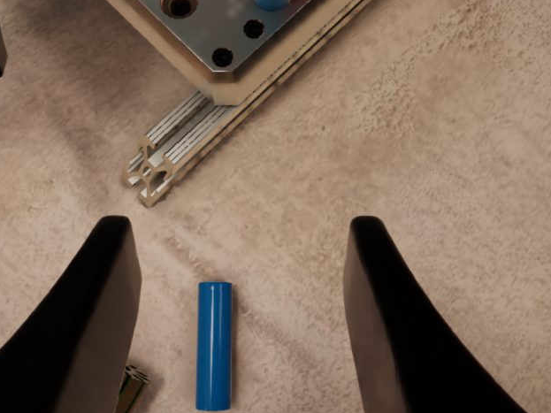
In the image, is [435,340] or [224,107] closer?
[435,340]

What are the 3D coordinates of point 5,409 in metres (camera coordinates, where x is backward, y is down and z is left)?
(-0.079, 0.027, 0.036)

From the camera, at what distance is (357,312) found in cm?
11.6

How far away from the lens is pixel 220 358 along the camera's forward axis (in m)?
0.308

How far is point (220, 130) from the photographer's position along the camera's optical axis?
34.0 cm

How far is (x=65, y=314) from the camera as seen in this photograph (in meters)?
0.095

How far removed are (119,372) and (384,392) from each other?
0.168 ft

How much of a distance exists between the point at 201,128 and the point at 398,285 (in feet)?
0.776

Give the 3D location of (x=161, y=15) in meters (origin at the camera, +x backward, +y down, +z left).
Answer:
(-0.295, -0.095, 0.057)

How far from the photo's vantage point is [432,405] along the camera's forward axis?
0.081 meters

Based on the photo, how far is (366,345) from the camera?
0.361 feet

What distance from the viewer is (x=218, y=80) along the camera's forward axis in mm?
292

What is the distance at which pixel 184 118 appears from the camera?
1.066ft

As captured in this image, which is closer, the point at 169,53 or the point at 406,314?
the point at 406,314

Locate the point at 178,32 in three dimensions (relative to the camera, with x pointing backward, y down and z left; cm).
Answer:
(-29.3, -8.6, 4.8)

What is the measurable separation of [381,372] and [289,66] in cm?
27.2

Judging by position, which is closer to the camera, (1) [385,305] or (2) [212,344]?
(1) [385,305]

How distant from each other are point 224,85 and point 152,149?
0.060m

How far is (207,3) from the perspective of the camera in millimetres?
297

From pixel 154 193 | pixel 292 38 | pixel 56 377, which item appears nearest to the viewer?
pixel 56 377

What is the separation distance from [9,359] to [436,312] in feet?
0.216

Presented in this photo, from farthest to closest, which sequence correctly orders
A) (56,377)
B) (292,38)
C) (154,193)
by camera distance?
(154,193), (292,38), (56,377)

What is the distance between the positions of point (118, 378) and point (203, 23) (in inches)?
8.57
